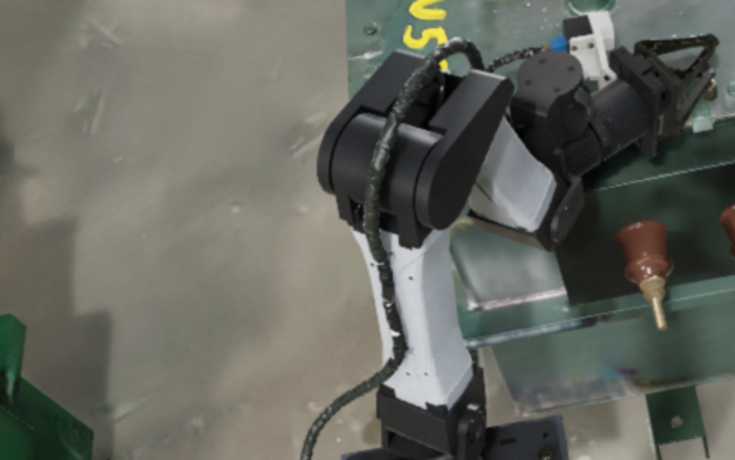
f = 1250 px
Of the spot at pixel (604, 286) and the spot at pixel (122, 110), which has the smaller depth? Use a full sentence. Comparing how far the spot at pixel (604, 286) and the spot at pixel (122, 110) are from the camera, the nearer is the spot at pixel (604, 286).
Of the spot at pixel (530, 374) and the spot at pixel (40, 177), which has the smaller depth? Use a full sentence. Comparing how far the spot at pixel (530, 374) and the spot at pixel (40, 177) are from the camera, the nearer is the spot at pixel (530, 374).
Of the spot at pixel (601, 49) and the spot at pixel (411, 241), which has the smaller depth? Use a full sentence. Comparing how far the spot at pixel (601, 49) and the spot at pixel (411, 241) are from the camera, the nearer is the spot at pixel (411, 241).
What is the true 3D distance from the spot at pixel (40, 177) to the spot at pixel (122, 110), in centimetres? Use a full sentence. The straight-line distance between the spot at pixel (40, 177) and the spot at pixel (122, 110) is 21 cm.
